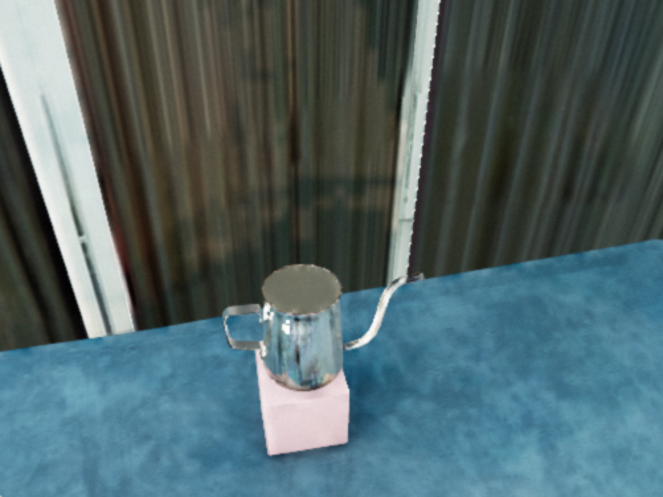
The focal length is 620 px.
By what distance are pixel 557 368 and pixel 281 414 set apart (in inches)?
11.53

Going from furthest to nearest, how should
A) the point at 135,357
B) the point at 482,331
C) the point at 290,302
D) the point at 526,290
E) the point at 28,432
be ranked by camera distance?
the point at 526,290 > the point at 482,331 > the point at 135,357 > the point at 28,432 > the point at 290,302

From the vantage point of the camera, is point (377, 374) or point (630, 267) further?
point (630, 267)

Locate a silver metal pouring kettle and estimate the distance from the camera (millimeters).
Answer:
(293,356), 487 millimeters

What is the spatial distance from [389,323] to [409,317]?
0.024m

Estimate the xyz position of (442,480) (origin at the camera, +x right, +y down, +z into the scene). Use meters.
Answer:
(0.092, 0.194, 0.518)

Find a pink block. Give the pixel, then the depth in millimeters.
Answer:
(314, 420), 518 millimeters

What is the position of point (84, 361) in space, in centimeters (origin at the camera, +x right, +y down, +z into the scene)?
(-25.1, 11.5, 61.7)

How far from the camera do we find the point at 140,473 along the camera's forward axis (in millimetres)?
513

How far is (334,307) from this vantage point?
480 mm

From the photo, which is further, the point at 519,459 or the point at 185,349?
the point at 185,349

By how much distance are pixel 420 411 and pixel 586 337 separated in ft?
0.695

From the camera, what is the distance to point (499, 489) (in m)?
0.512

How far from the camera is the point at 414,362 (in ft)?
2.058

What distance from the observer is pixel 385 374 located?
0.613 m

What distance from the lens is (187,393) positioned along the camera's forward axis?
0.587 m

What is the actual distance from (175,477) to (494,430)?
0.283 m

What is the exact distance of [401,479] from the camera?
518 millimetres

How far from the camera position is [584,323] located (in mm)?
682
